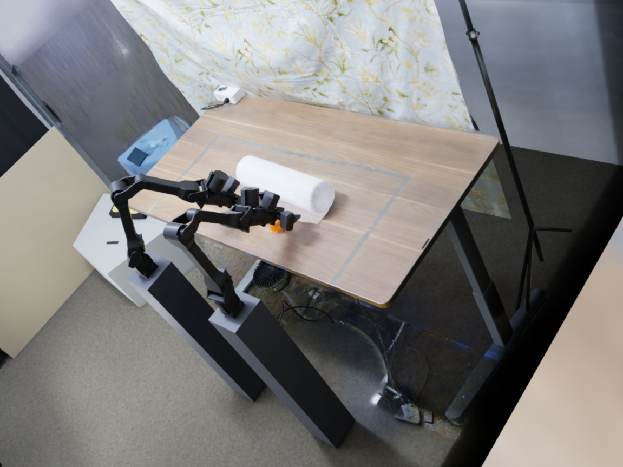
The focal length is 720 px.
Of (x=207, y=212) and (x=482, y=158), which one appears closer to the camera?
(x=207, y=212)

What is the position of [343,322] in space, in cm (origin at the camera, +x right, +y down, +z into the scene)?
(15.1, 41.2, 334.3)

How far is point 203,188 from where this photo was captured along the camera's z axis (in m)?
2.552

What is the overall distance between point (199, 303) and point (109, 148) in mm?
1885

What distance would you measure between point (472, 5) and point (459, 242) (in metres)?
1.200

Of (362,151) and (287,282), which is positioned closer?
(362,151)

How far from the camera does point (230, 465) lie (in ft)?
10.150

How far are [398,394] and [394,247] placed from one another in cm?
92.0

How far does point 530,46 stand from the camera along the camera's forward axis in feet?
9.971

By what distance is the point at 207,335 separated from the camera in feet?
9.683

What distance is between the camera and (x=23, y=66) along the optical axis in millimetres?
3912

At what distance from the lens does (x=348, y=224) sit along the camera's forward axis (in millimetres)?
2457

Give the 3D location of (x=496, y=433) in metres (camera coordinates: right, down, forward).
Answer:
(0.691, 0.748, 2.691)

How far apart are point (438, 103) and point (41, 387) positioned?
2.688 m

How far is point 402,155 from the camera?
2.573m

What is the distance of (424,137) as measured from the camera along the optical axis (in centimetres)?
258.6

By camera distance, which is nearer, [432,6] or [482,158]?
[432,6]
